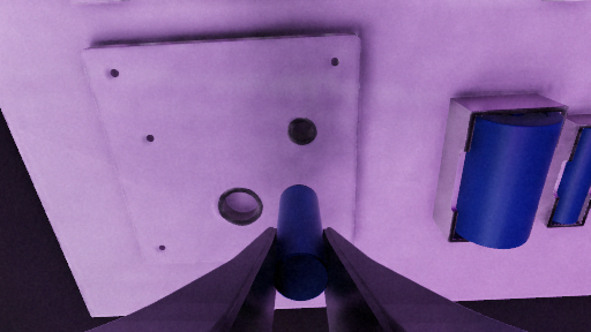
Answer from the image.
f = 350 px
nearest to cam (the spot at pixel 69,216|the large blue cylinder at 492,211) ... the large blue cylinder at 492,211
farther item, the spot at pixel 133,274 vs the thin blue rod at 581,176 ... the spot at pixel 133,274
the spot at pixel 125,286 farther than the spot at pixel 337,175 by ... 41 mm
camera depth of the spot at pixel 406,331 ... 38 mm
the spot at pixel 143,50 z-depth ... 139 mm
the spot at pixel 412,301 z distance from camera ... 50 mm
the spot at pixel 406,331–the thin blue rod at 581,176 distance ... 171 mm
